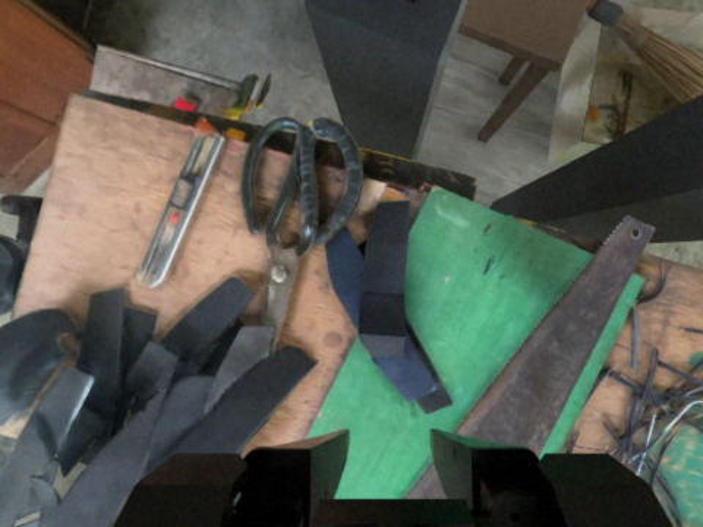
The vector from the dark grey oval scrap at pixel <0, 378> to the black-handled scissors at pixel <280, 262> has a length of 23.1 centimetres.
The camera is separated from the green board at pixel <479, 311> by 25.4 centimetres.
Comparing the black rubber strip at pixel <381, 251> and point <557, 510>, the smaller distance from the camera belongs to point <557, 510>.
In the comparison between point <381, 46> and the rusty hand saw at pixel <551, 369>, the closer to the camera is the rusty hand saw at pixel <551, 369>.
From the lens, the black-handled scissors at pixel <280, 262> is about 27.7 centimetres away.
